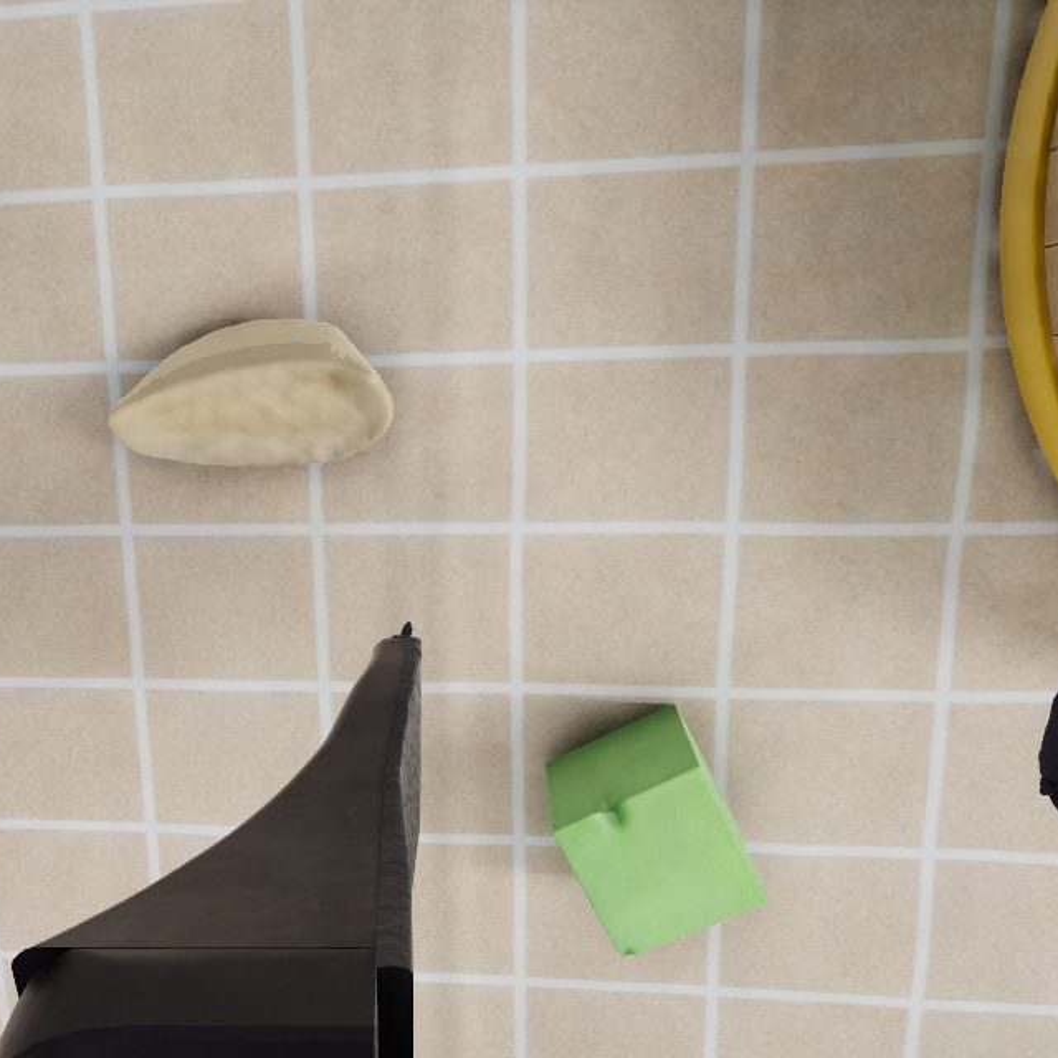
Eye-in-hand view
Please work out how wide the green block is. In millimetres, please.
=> 35 mm
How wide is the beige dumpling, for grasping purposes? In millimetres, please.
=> 32 mm
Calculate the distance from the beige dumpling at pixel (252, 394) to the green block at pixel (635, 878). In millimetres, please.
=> 129 mm
